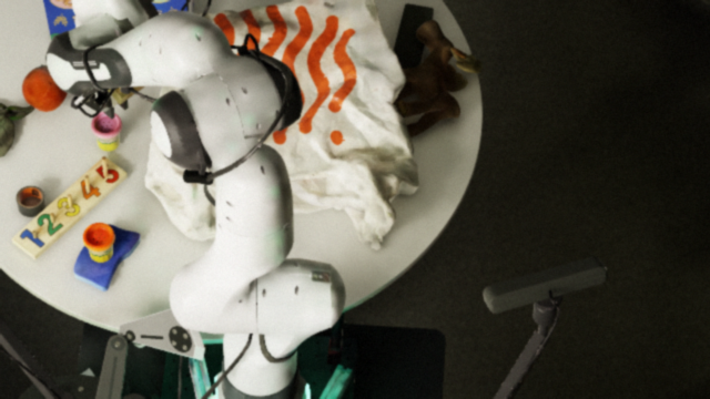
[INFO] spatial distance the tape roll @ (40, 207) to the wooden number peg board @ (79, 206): 0.06 metres
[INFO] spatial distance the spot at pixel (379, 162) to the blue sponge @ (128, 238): 0.43 metres
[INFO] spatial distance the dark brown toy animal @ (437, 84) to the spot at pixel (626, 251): 1.27 metres
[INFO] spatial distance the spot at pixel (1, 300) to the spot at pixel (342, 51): 1.36 metres
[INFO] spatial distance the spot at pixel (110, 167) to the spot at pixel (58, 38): 0.45 metres
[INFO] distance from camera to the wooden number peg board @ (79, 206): 4.48 metres
